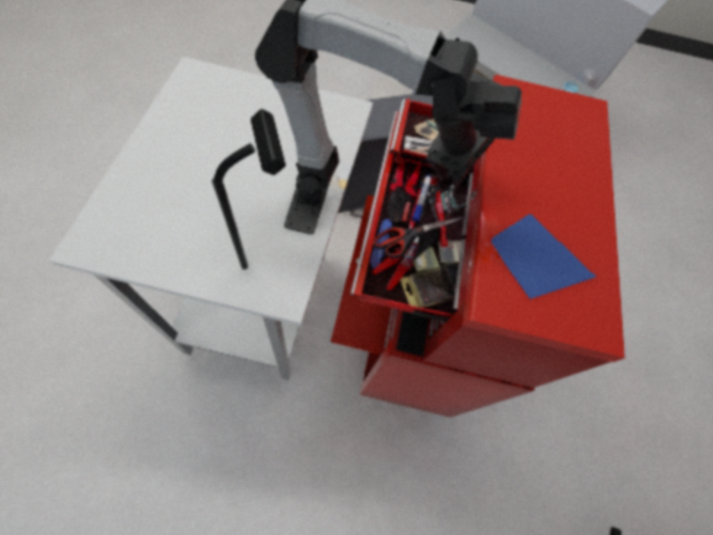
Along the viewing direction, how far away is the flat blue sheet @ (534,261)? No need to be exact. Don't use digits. seventy-five centimetres
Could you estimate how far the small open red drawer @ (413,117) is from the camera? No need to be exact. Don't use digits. one hundred three centimetres
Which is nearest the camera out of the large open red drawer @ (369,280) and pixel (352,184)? the large open red drawer @ (369,280)
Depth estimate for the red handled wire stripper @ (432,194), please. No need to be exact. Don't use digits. ninety-seven centimetres
